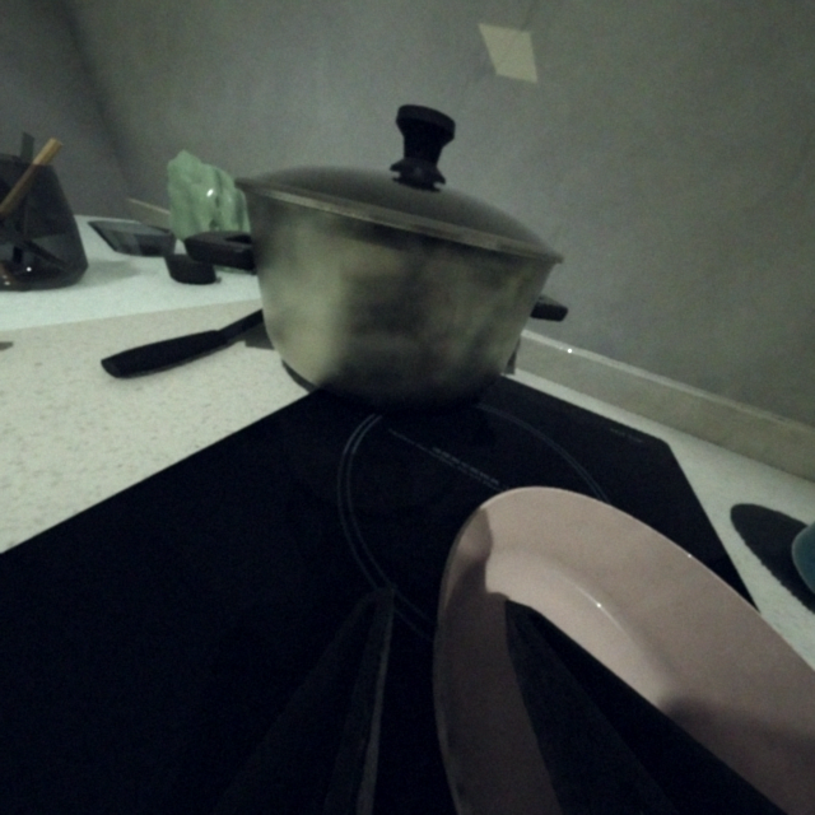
> Where does the lidded pot at (413, 186) sit laterally compared with the fingertips (cm)? Just the number. Use signs: + is left.
0.5
> Sideways distance, fingertips to the black-handled utensil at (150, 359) (cm)? Just the number. Use signs: + is left.
20.7
> How far should the fingers shift up or down, in the wrist frame, to be in line with the cooking pot at (308, 260) (cm)? Just the number. Use signs: + is down.
-14.3
> In tool terms, how much left/right and up/down until the tool tip points at the spot at pixel (473, 324) (cm)? Just the number. Count left and down as positive.
(-3.3, -11.7)
> Please estimate the fingertips' distance from the spot at pixel (134, 655). Give it in cm. Just the number.
10.3
